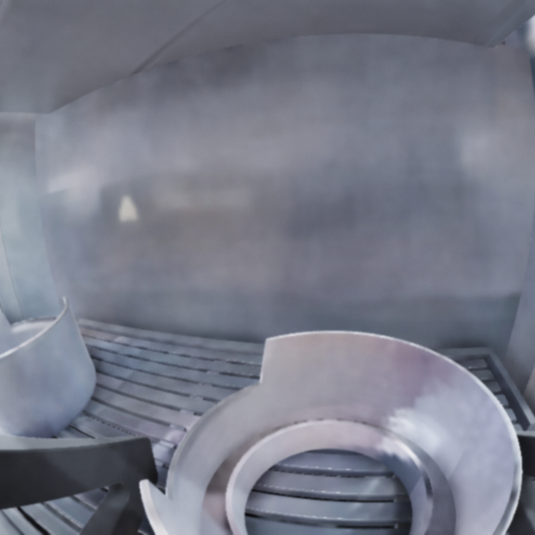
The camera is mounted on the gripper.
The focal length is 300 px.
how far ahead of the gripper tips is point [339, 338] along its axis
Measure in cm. 1.8 centimetres
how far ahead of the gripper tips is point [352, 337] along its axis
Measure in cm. 1.7 centimetres
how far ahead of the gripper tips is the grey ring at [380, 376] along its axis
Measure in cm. 1.8 centimetres
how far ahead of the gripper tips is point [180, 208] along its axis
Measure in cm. 6.1 centimetres
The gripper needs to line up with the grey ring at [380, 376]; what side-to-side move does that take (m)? Right by 0.017 metres
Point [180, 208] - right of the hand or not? No
